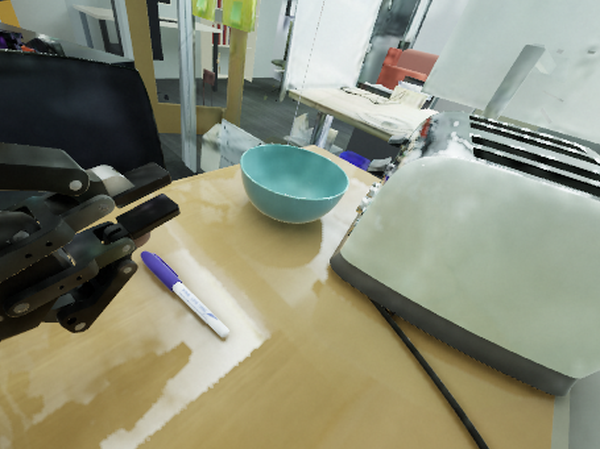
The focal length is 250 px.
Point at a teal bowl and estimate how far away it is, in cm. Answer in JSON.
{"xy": [289, 191], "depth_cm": 46.1}
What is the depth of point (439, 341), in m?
0.283
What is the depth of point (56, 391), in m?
0.196
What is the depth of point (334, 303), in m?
0.299
